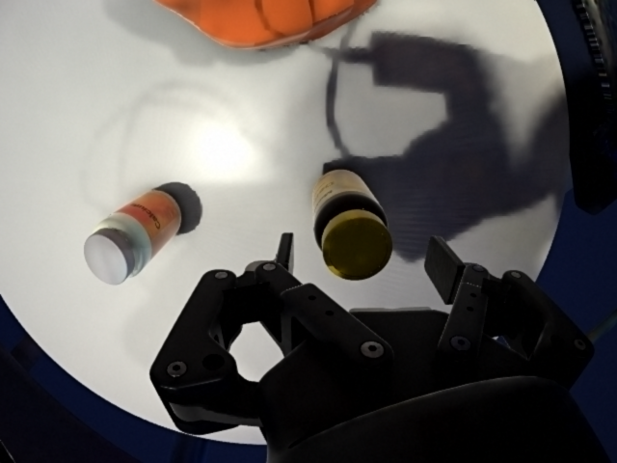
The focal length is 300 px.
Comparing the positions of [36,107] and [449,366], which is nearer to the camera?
[449,366]

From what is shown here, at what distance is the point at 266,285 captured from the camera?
103 mm

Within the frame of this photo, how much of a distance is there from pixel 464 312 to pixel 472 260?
24.3cm

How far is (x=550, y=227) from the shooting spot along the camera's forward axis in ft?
0.886

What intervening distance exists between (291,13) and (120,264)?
0.203m

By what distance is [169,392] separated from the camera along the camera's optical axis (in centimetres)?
6.1

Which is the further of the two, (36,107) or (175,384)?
(36,107)

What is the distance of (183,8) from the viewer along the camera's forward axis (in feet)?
0.484

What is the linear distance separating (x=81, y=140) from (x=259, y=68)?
0.659 ft

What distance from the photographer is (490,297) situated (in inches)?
3.51

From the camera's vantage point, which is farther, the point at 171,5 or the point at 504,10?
the point at 504,10

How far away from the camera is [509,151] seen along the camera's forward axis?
239 mm

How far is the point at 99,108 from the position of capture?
0.222 meters

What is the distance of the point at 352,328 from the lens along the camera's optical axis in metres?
0.077

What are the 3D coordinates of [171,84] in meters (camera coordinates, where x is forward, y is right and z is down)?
(0.218, -0.121, -0.129)

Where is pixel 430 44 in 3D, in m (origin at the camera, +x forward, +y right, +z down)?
(0.204, 0.105, -0.160)

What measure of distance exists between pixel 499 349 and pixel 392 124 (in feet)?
0.676
